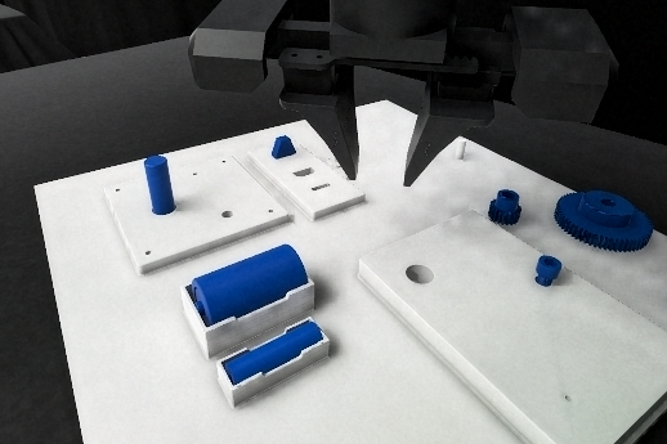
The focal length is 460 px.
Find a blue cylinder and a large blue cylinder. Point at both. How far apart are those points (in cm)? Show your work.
Blue cylinder: pixel (164, 202), depth ≈ 33.8 cm
Large blue cylinder: pixel (258, 272), depth ≈ 25.5 cm
Gap in the image plane ≈ 8.5 cm
Depth gap = 33.8 - 25.5 = 8.3 cm
Straight-line distance = √(gap in the image plane² + depth gap²) = √(8.5² + 8.3²) = 11.9 cm
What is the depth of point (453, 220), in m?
0.329
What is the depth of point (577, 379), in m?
0.219
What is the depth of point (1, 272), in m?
0.308
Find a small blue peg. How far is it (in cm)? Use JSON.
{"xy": [546, 274], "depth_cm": 26.7}
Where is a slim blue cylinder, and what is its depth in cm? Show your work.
Location: (277, 350)
Edge pixels: (229, 377), (320, 331)
Size in the image = √((320 - 229)² + (377 - 331)²) = 102 px
Real size ≈ 5.0 cm
Depth = focal length · real size / size in the image = 460 · 5.0 / 102 = 22.5 cm
